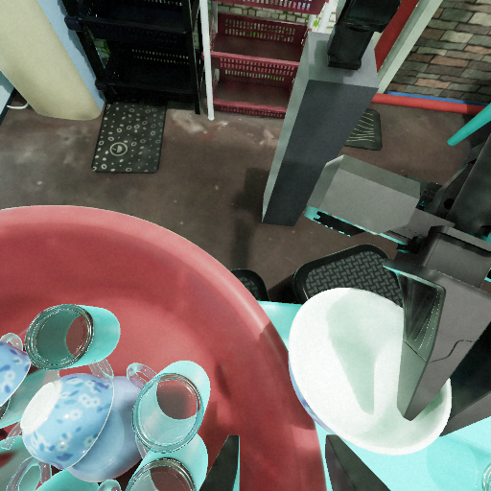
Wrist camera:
Along the approach axis only, how far from the fingertips to the spot at pixel 436,311 in centimeters?

Something like 2.0 centimetres.

Left of the end effector or right of it, where's the spot at pixel 202,302?

Left, no doubt.

State the distance between the gripper fingertips and the cup at 68,345. (in centimeters)

approx 24.1 centimetres

In this image, is the clear glass mug at 183,399 less than 30 centimetres from the tips of the fingers?

yes

The spot at pixel 436,311 relative to the end effector axis, up/down, as seen from the wrist camera in centimeters?

Approximately 4.5 centimetres up.

